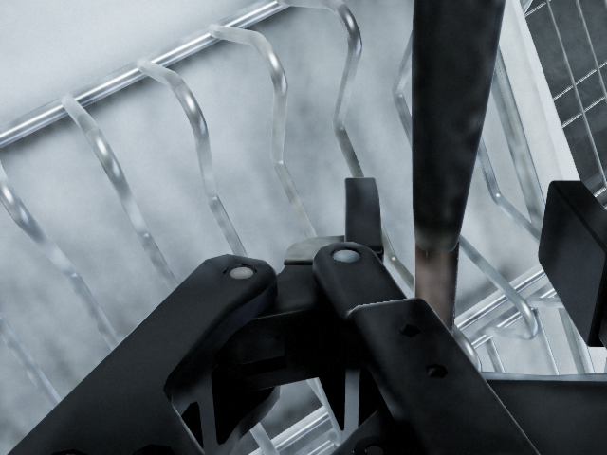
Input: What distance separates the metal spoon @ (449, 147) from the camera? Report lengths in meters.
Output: 0.189 m.
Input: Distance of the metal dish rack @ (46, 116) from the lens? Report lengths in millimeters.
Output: 194 mm.
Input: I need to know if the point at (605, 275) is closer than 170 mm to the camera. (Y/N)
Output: Y.
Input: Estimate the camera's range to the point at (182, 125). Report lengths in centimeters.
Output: 23.1 cm.
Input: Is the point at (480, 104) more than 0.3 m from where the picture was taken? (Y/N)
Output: N.
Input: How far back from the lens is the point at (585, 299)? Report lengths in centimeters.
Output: 13.9 cm.
